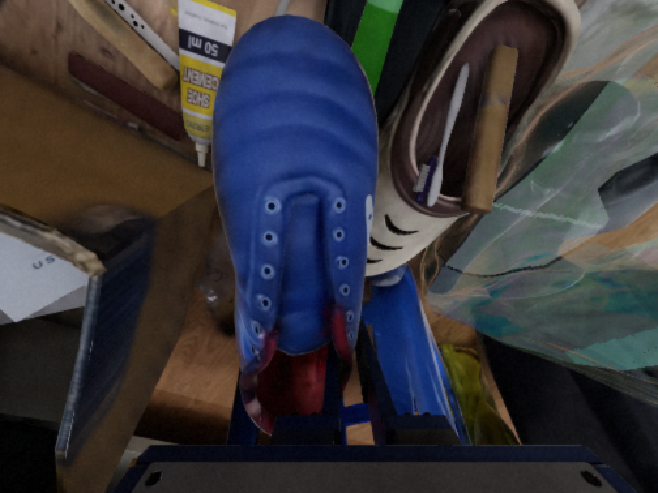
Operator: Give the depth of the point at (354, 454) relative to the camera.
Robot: 81 mm.
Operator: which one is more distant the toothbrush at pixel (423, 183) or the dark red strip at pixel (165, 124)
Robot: The dark red strip.
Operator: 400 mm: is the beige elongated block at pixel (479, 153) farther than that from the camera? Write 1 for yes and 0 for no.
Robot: 0
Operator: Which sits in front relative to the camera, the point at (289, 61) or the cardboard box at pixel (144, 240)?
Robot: The point at (289, 61).
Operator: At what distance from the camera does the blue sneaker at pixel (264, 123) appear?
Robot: 104 mm.
